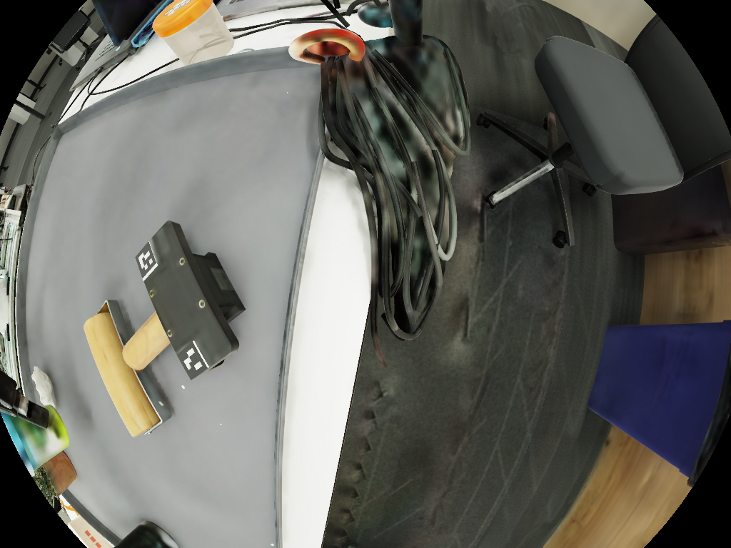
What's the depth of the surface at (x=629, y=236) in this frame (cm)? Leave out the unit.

80.2

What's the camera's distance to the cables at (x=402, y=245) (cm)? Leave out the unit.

18.1

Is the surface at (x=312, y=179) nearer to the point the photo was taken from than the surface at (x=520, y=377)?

yes

